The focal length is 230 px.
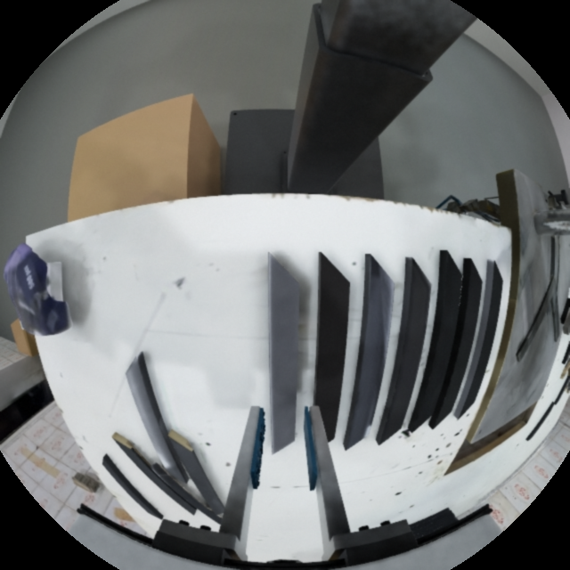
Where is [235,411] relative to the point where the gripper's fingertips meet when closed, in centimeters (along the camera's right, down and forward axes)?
(-4.1, 1.7, 3.3)

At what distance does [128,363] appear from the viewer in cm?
15.8

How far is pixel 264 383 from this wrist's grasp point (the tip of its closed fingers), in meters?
0.035

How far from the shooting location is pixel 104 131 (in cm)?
49.5

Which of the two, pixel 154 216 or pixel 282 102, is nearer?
pixel 154 216

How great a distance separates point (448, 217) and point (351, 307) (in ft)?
0.369

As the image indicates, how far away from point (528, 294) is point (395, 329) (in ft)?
0.656

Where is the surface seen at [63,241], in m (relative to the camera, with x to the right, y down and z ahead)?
(-0.215, -0.042, 0.143)

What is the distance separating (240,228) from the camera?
14.5 centimetres

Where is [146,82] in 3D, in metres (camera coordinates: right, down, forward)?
(-0.881, -1.288, 0.832)

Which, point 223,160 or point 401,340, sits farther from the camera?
point 223,160

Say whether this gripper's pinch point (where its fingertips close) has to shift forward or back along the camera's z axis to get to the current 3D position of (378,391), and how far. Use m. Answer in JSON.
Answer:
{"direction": "forward", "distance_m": 0.021}

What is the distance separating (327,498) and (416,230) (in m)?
0.174

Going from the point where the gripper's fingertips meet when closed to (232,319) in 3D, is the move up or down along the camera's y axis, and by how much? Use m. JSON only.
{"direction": "up", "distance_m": 0.063}

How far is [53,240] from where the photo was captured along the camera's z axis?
0.142 metres

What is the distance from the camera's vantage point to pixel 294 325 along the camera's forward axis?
0.471 ft

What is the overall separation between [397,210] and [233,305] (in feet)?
0.445

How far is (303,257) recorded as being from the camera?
149 mm

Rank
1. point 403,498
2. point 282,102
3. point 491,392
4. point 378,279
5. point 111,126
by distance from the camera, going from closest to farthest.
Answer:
1. point 378,279
2. point 491,392
3. point 403,498
4. point 111,126
5. point 282,102

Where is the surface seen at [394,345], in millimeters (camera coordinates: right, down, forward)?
(85, 47, 159)

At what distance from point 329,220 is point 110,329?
0.651 feet

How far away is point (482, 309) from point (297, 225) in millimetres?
191

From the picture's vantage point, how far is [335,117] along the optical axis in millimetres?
266

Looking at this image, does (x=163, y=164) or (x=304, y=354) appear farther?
(x=163, y=164)

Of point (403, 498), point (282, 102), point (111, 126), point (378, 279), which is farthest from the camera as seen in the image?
point (282, 102)

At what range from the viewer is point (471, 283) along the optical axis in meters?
0.143

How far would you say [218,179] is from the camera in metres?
0.926
